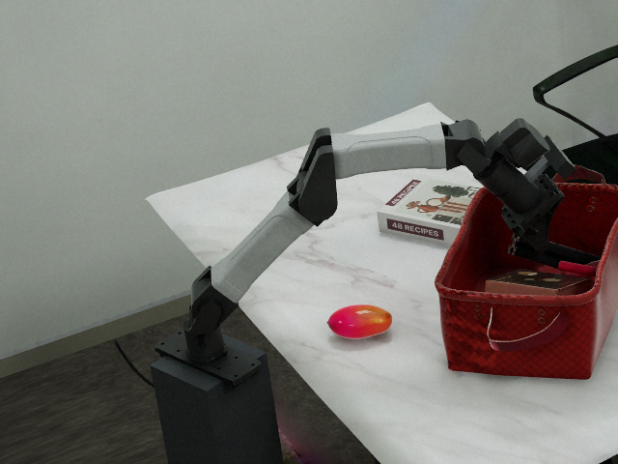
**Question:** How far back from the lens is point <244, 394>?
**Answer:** 3.75m

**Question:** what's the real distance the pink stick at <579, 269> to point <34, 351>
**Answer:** 1.83m

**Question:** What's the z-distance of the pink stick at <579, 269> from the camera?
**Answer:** 3.74m

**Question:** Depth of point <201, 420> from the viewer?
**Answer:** 3.73m

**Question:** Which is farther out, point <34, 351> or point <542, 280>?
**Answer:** Point <34, 351>

